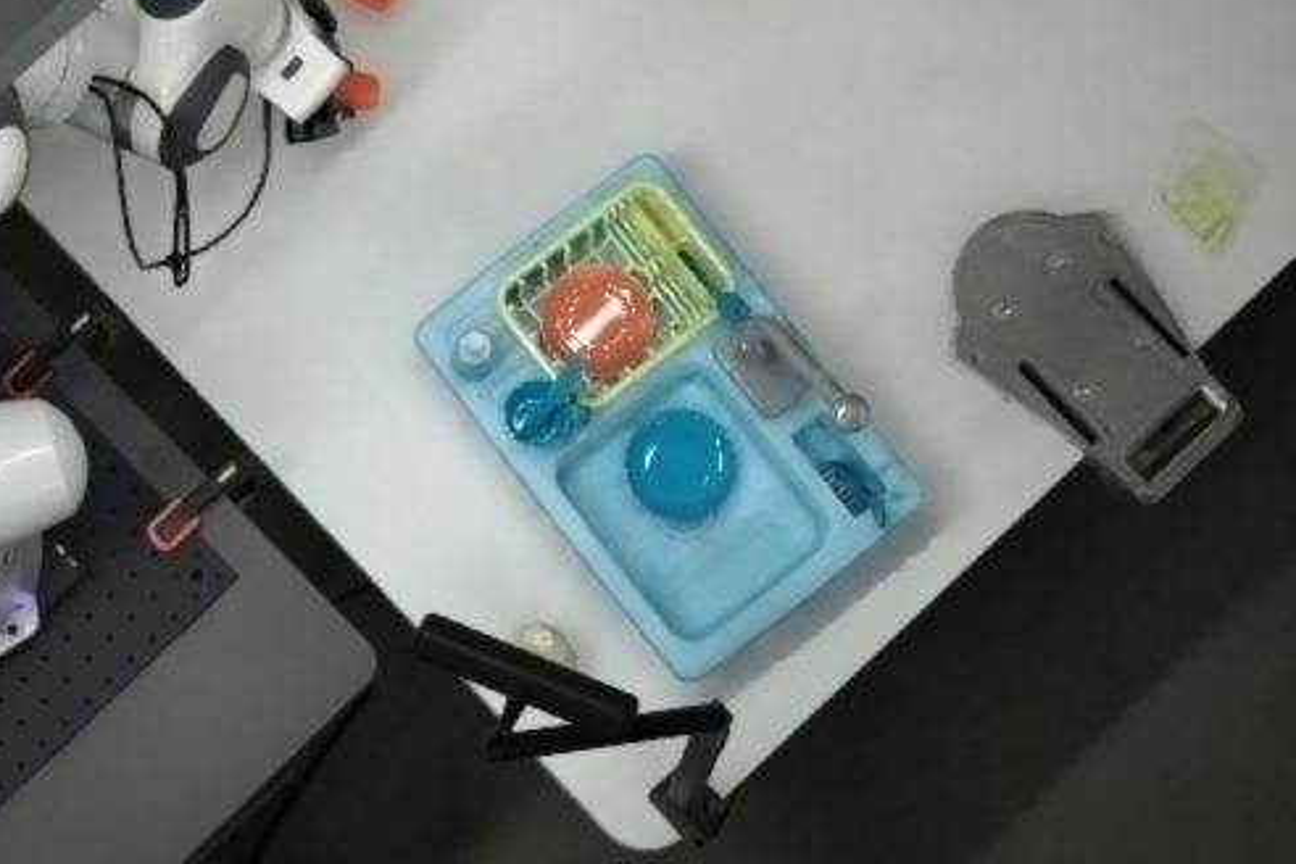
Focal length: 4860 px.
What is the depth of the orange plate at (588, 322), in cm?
420.9
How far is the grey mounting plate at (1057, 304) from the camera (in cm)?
425.2
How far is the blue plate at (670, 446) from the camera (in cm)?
425.2
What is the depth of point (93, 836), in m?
4.059
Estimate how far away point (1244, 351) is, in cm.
494.8
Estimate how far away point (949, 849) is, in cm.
483.6
